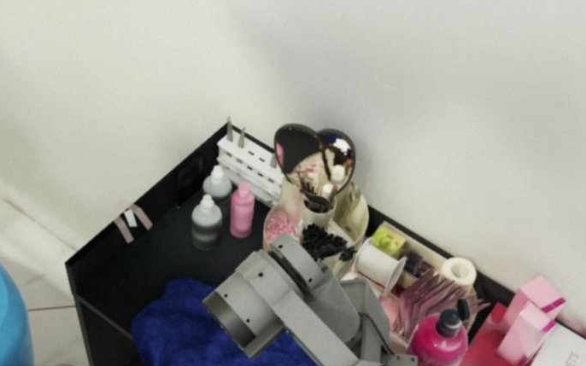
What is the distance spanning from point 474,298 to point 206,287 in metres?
0.388

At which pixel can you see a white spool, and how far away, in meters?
(391,270), 1.091 meters

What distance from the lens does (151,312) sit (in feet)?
3.584

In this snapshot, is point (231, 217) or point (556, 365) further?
point (231, 217)

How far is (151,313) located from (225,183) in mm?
228

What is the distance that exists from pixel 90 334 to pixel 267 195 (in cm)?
35.8

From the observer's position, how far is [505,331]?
1.097 metres

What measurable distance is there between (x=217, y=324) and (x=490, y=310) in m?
0.409

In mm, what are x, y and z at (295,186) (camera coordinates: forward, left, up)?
(1146, -4, -5)

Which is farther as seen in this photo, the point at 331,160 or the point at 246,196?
the point at 246,196

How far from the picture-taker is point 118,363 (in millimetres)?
1390

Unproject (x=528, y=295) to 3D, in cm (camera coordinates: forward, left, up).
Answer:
(101.2, -30.8, -14.8)

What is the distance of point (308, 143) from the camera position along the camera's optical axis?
107.0cm

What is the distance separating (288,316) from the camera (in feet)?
2.226

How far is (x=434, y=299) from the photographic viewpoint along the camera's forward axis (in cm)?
105.8

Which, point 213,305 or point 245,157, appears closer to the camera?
point 213,305

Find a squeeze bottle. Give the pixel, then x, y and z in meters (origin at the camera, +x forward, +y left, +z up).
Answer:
[211, 228], at (1.152, 0.121, -0.067)

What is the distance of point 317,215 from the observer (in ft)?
3.616

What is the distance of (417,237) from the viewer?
3.826 feet
